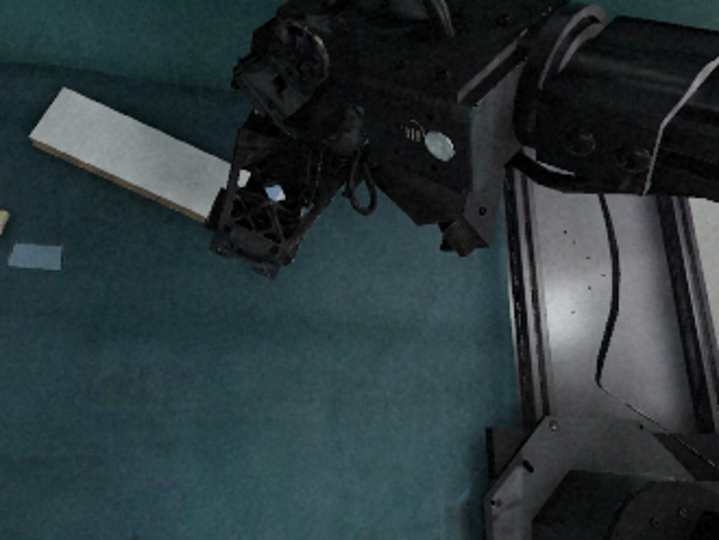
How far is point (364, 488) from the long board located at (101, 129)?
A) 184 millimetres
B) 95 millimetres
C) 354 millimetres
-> C)
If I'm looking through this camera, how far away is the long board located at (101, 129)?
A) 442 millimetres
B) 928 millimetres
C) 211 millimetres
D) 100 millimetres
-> A)
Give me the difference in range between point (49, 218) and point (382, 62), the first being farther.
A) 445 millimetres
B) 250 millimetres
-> B)
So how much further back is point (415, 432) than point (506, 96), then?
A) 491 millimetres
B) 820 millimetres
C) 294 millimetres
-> C)
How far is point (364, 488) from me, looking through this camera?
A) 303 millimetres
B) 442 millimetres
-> B)
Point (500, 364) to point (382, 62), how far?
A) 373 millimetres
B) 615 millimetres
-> A)
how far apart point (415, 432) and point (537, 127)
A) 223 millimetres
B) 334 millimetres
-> B)
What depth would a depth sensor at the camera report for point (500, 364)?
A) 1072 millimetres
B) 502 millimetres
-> B)
